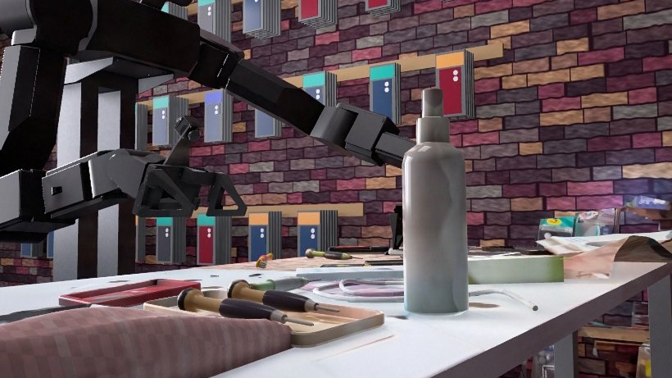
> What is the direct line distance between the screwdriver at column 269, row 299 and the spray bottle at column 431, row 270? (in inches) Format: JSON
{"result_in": 4.9}
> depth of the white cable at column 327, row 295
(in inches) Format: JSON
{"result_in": 21.7}
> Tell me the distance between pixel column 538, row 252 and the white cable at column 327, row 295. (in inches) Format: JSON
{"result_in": 25.9}
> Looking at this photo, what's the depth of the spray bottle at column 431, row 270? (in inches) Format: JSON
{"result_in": 17.5}
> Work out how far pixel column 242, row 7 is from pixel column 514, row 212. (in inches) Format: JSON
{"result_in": 57.4}
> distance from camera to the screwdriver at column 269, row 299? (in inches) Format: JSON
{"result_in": 18.4}
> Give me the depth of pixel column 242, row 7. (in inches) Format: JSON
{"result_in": 102.8}
